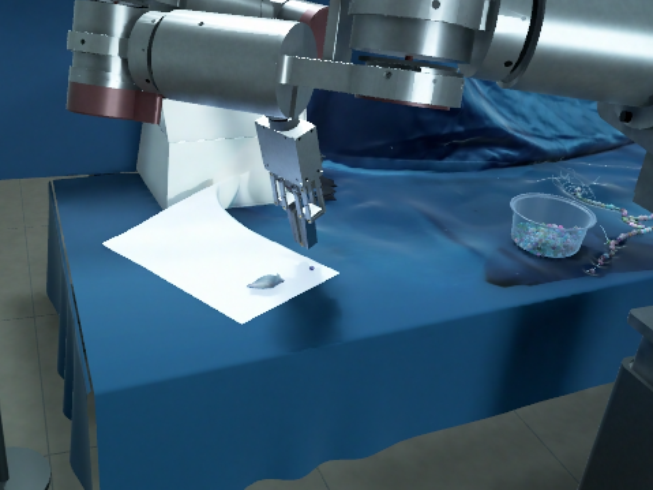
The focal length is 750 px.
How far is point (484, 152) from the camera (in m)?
1.584
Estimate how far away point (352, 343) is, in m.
0.998
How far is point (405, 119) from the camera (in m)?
1.479
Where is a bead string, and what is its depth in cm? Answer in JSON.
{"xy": [633, 223], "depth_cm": 139.5}
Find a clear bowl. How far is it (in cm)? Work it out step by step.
Pixel: (537, 204)
Edge pixels: (514, 214), (584, 236)
Apparent size = sqrt((584 - 514)^2 + (236 - 214)^2) = 73 px
Real size: about 11.8 cm
Distance = focal length * real size / apparent size = 750 * 11.8 / 73 = 121.2 cm
